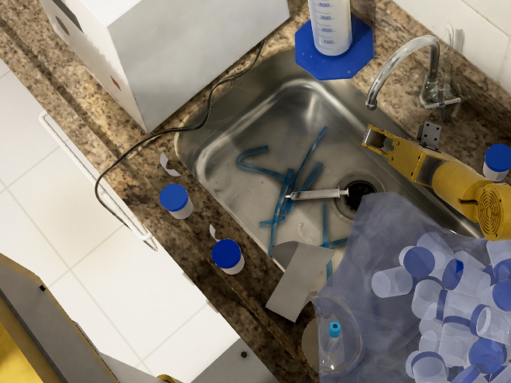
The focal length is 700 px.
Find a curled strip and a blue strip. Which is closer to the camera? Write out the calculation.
Curled strip: pixel (298, 256), depth ≈ 111.4 cm
Blue strip: pixel (285, 184), depth ≈ 136.1 cm
Compare the depths: 111.4 < 136.1
Closer: curled strip
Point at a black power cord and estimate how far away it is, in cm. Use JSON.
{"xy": [140, 143], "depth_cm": 122.9}
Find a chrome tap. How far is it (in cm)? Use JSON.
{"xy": [431, 92], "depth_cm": 118.1}
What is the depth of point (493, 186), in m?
0.754
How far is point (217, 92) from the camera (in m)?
1.285
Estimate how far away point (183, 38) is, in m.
1.123
